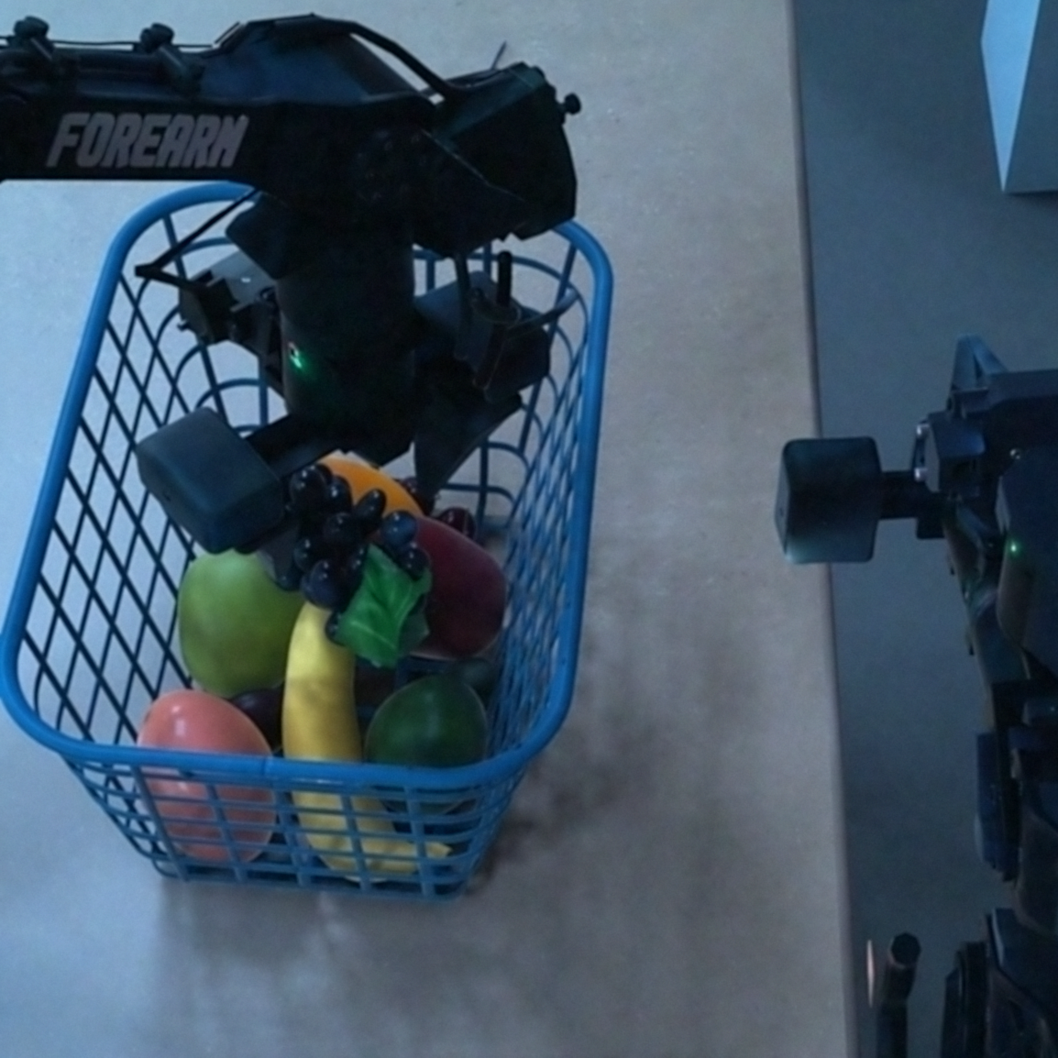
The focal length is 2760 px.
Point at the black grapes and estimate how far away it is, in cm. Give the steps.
Position in the image: (379, 578)
Edge pixels: (309, 602), (405, 509)
Size in pixels = sqrt((405 - 309)**2 + (602 - 509)**2) = 134 px
True size ~ 6.4 cm
Depth = focal length * true size / size in pixels = 2760 * 6.4 / 134 = 131.8 cm
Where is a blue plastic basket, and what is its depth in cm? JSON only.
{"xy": [38, 728], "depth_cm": 112.8}
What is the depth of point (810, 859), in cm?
130.6
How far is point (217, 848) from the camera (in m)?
1.242
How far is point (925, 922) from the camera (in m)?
2.389
